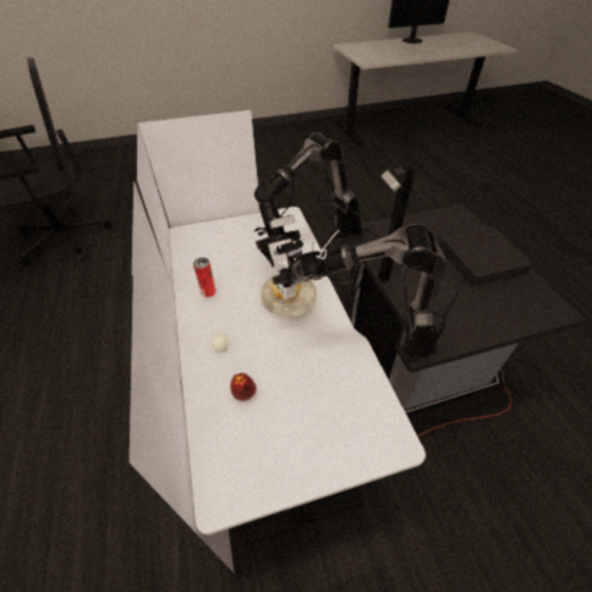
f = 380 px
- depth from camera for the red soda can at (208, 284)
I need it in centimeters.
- 132 centimeters.
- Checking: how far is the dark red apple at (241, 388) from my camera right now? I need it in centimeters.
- 104 centimeters.
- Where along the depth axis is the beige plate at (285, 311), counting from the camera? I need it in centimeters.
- 129 centimeters.
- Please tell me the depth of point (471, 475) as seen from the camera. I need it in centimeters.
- 165 centimeters.
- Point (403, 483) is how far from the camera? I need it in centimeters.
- 163 centimeters.
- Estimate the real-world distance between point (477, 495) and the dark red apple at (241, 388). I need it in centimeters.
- 123 centimeters.
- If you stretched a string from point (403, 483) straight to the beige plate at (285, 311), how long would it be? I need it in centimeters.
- 97 centimeters.
